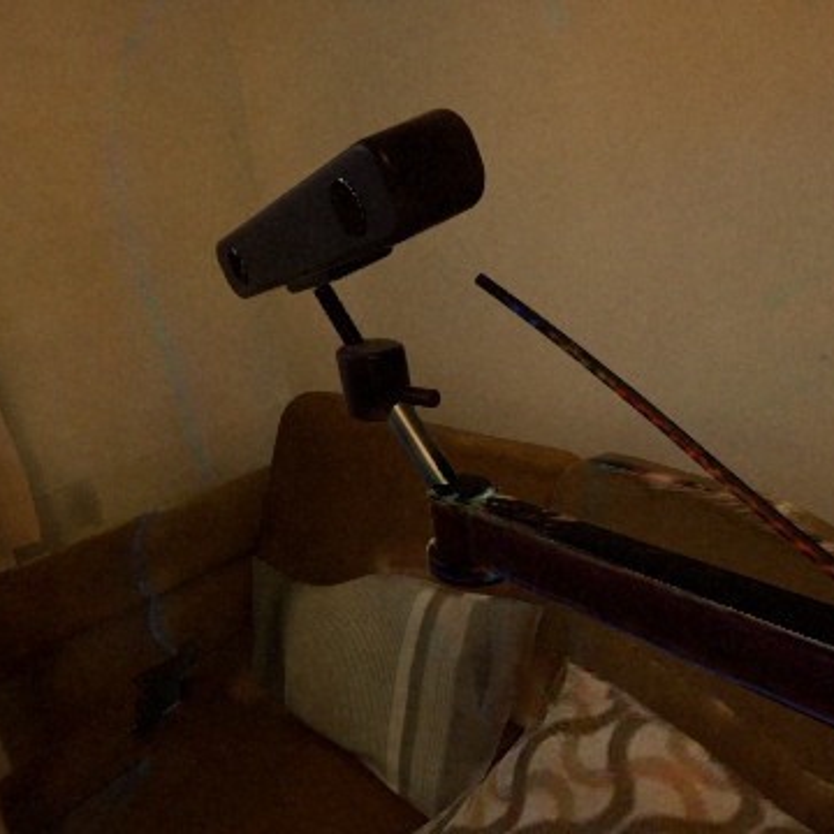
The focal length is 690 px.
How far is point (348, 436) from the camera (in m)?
1.37
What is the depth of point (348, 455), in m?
1.35
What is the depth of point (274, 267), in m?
0.28
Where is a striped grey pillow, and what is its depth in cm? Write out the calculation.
Pixel: (413, 703)
Edges: (358, 761), (400, 574)
Span in the image = √((400 - 358)² + (761 - 574)²) = 192 px
Actual span ≈ 29.1 cm
Distance from the camera = focal length · actual span / span in the image = 690 · 29.1 / 192 = 104.6 cm
